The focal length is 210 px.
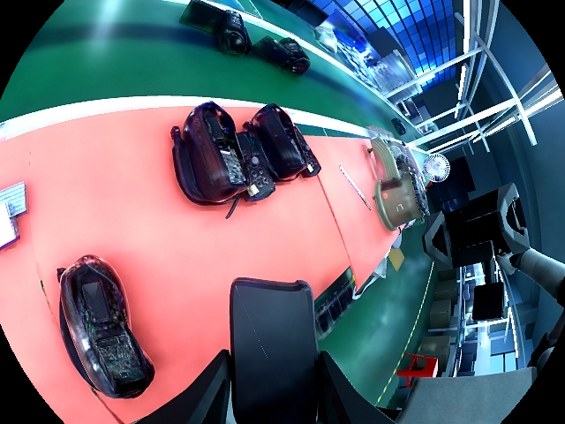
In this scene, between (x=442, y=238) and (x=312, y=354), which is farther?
(x=442, y=238)

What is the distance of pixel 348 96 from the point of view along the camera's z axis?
690 mm

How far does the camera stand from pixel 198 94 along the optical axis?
0.258 meters

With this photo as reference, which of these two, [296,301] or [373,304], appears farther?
[373,304]

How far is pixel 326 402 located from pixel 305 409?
13 millimetres

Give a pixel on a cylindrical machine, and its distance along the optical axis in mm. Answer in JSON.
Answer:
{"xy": [405, 193], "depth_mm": 441}

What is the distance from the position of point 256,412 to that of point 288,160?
247mm

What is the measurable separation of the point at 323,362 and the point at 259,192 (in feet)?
0.642

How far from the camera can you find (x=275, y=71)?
0.413 metres

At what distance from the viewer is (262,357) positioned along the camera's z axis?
0.077m

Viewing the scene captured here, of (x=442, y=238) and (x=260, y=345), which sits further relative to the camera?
(x=442, y=238)

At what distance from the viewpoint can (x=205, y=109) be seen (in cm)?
19.7

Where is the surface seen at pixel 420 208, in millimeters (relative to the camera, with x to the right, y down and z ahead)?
(322, -7, 414)

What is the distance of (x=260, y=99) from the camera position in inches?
13.61

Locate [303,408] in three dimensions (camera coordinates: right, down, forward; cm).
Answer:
(1.0, 9.3, 6.8)

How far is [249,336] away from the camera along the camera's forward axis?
8.0 cm

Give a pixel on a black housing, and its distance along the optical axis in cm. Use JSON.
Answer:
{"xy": [207, 179], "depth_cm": 18.1}

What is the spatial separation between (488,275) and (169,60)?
0.531 meters

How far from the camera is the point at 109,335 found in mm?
97

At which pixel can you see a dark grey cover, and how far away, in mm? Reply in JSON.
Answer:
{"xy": [277, 340], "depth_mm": 80}
